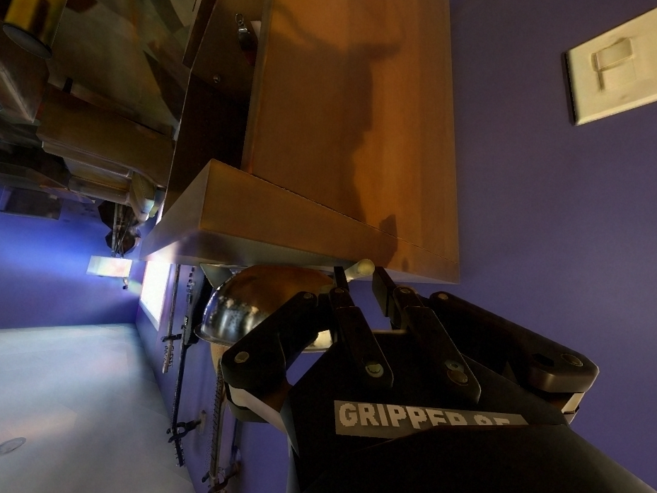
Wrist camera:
1. Checking: how far is the drawer @ <203, 18> from my camera right now? Measure in inches. Digits only.
13
2. What's the camera depth reading for the yellow post @ <38, 30>? Measure in inches. Digits only.
16
3. Pick the farther one: the spot at pixel <71, 491> or the spot at pixel <281, 335>.
spot at pixel <71, 491>
4. What's the straight distance from the yellow post @ <38, 30> over to the drawer @ <203, 18>? Measure in inches. Digits only.
18
5. Okay, how far behind the spot at pixel <399, 131> does the spot at pixel <126, 479> sit? Measure in inches. Digits only.
28
